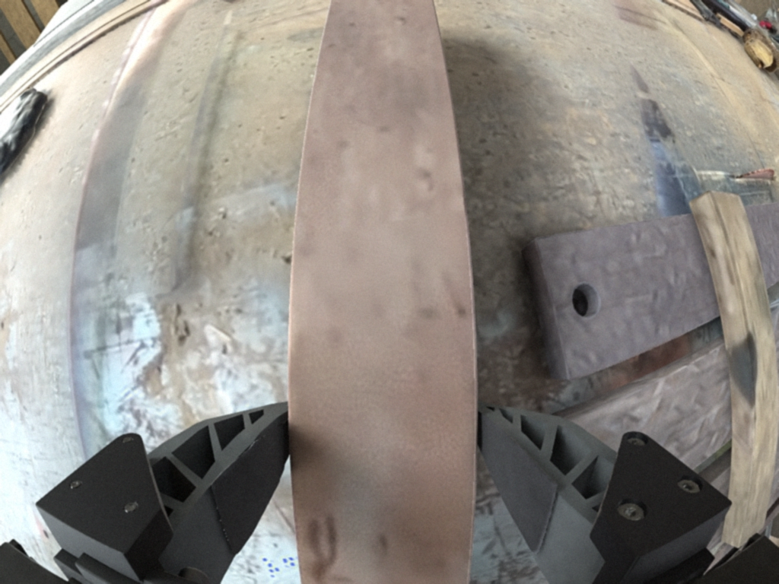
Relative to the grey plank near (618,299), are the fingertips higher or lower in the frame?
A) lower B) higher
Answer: A
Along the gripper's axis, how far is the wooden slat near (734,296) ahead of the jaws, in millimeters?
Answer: 12 millimeters
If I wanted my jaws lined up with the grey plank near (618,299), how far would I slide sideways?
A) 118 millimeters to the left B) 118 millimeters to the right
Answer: B
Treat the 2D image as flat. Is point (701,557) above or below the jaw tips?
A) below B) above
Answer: A
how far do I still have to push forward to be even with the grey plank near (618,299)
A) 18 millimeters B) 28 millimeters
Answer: B
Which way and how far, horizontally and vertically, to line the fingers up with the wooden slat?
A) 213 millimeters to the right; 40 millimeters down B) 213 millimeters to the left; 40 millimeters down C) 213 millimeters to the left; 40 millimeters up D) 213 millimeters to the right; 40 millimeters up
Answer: D
